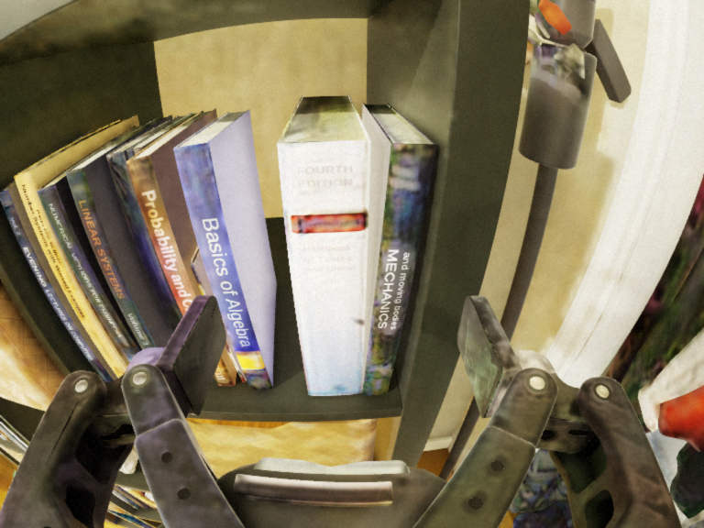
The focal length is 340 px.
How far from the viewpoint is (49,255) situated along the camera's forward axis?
0.680 feet

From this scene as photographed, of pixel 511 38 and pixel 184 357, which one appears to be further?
pixel 511 38

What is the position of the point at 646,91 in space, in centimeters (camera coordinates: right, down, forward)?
(40.4, -23.7, 30.6)

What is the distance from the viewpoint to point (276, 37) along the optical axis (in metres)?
0.44

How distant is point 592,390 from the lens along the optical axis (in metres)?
0.07

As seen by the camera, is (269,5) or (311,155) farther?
(269,5)

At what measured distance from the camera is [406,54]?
0.22 metres

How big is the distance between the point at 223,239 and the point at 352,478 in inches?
7.37

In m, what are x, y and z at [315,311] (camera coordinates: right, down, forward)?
(-0.026, 0.034, 0.247)

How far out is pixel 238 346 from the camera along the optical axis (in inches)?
10.86

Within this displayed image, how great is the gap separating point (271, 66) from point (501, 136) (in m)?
0.44

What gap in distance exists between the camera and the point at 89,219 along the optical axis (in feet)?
0.65

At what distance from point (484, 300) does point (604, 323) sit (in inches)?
21.87

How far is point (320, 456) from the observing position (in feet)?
1.20

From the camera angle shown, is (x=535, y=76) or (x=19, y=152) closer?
(x=19, y=152)

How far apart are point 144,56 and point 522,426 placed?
1.916 ft

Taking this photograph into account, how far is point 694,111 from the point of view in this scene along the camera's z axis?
0.876 feet
